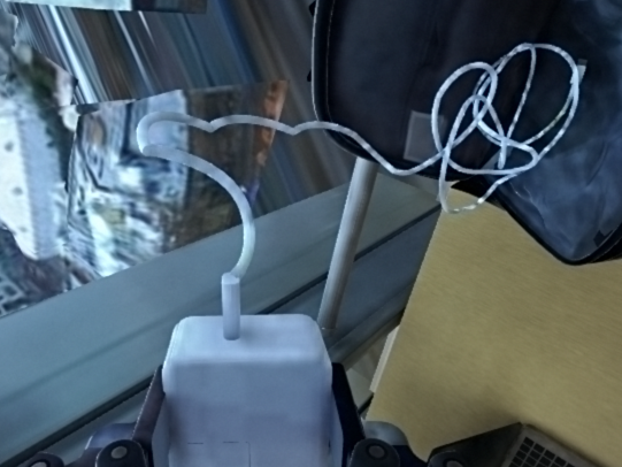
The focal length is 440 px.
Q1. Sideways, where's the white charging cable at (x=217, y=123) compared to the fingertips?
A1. 0.015 meters left

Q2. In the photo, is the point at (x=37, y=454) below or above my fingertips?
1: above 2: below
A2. 2: below

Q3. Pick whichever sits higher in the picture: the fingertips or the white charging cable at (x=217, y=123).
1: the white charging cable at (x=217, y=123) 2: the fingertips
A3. 1: the white charging cable at (x=217, y=123)

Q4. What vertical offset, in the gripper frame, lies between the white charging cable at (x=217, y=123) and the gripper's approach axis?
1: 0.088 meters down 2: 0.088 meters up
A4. 2: 0.088 meters up

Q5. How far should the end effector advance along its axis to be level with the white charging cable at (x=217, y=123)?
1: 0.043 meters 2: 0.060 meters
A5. 2: 0.060 meters

